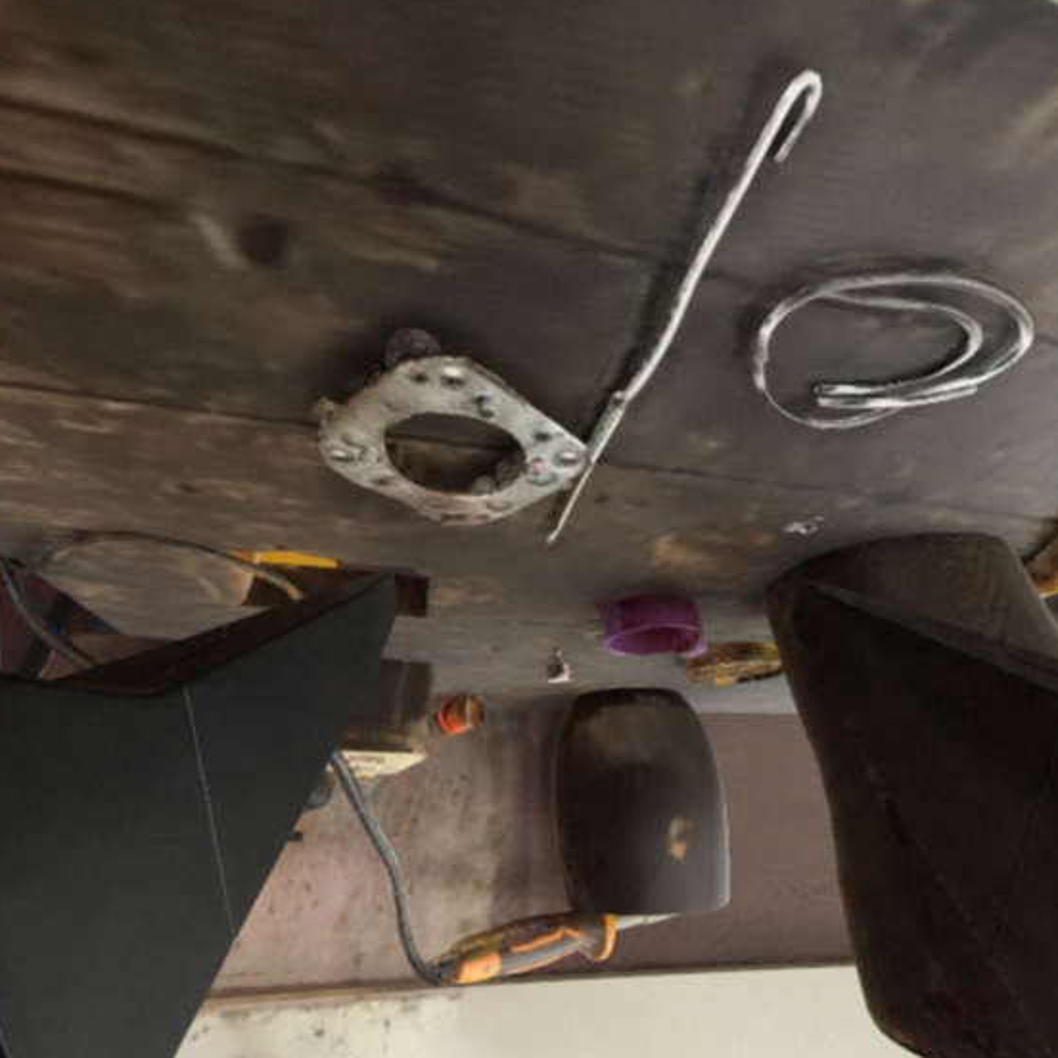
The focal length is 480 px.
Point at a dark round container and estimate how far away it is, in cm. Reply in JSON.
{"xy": [654, 827], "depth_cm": 36.7}
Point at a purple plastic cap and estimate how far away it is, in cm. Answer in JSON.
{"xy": [679, 614], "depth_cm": 24.3}
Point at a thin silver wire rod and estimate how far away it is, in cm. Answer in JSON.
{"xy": [796, 87], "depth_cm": 7.2}
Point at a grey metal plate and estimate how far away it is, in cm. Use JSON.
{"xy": [370, 414], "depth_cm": 11.7}
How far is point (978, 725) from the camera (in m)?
0.062
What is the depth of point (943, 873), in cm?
6.7
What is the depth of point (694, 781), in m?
0.392
